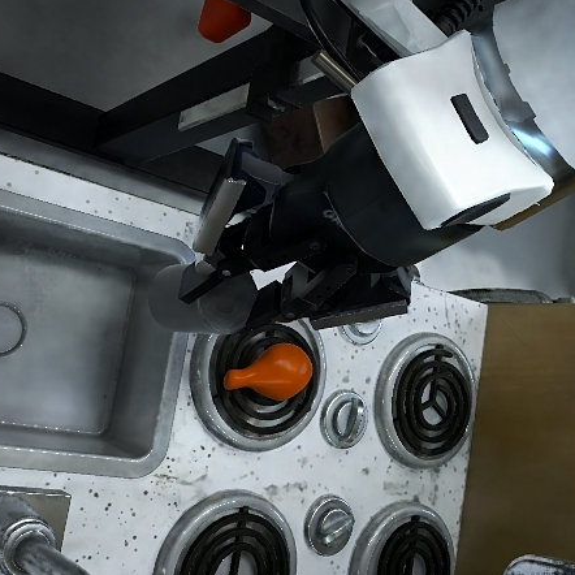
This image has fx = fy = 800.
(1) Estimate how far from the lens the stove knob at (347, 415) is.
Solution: 28.2in
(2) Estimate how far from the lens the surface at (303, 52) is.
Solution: 23.1in
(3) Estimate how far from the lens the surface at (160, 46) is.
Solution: 49.3in
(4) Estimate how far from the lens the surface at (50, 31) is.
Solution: 45.0in
